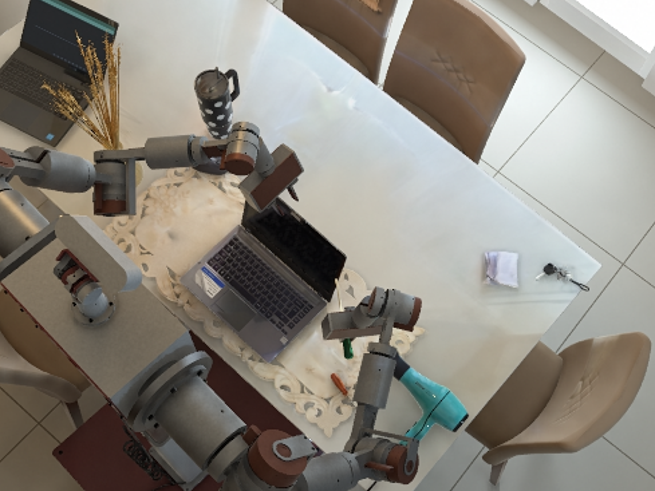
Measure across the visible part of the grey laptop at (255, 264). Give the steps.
True span: about 34.6 cm
Opposite edges: (224, 236), (315, 317)
Apparent span = sqrt((315 - 224)^2 + (317 - 236)^2) = 122 px
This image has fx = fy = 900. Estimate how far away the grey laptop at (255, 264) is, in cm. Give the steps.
Distance = focal length * true span / apparent span = 900 * 34.6 / 122 = 255.2 cm
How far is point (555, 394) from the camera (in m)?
2.697
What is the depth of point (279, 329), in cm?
242.0
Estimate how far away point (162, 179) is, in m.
2.584
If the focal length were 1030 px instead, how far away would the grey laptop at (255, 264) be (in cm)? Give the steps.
Distance = focal length * true span / apparent span = 1030 * 34.6 / 122 = 292.1 cm
